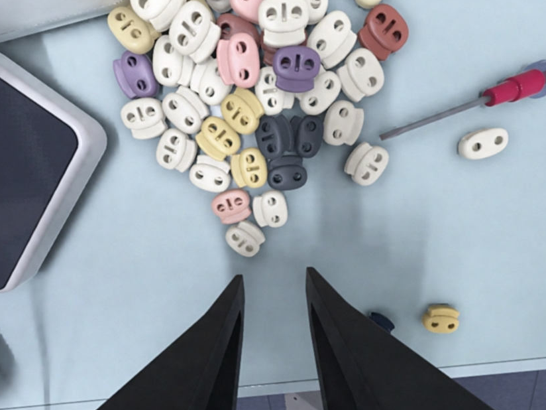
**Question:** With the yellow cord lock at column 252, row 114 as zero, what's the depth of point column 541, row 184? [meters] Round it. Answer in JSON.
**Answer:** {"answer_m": 0.02}

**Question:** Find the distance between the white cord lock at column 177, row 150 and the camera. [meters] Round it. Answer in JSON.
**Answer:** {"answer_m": 0.12}

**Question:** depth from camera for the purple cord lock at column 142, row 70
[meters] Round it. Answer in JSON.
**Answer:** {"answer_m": 0.11}

